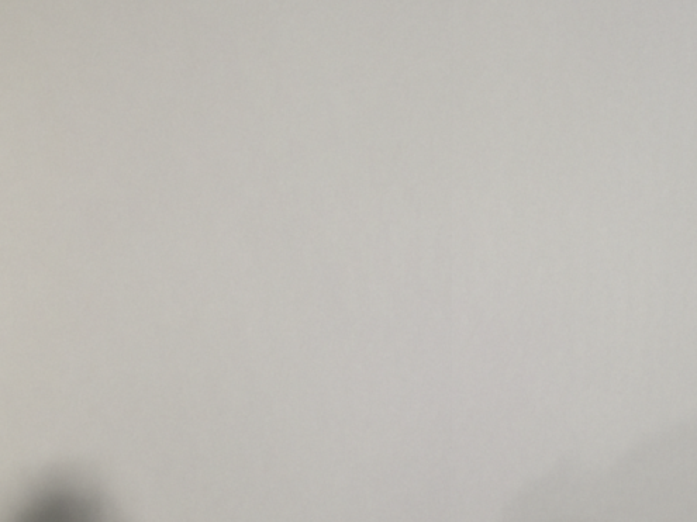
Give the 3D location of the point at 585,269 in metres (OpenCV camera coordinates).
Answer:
(0.027, 0.001, 0.119)

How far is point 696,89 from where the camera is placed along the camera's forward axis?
0.12 meters

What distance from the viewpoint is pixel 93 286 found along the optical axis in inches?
3.31

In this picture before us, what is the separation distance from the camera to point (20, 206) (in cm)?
7.9

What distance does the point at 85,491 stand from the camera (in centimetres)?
8.9

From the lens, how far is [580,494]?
0.13 meters

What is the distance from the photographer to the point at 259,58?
0.286ft

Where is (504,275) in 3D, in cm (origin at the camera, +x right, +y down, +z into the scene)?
(1.7, 0.1, 11.1)

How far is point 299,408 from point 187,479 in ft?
0.04

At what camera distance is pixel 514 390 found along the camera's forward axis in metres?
0.12

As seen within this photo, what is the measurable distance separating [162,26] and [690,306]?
81mm

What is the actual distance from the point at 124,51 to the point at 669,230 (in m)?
0.07

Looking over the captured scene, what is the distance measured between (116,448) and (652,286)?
69 millimetres

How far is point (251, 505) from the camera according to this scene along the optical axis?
100 mm

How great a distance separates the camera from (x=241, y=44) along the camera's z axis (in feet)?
0.28

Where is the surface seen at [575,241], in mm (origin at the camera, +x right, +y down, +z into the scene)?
(25, -2, 116)

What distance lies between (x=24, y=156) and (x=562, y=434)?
7.3 centimetres
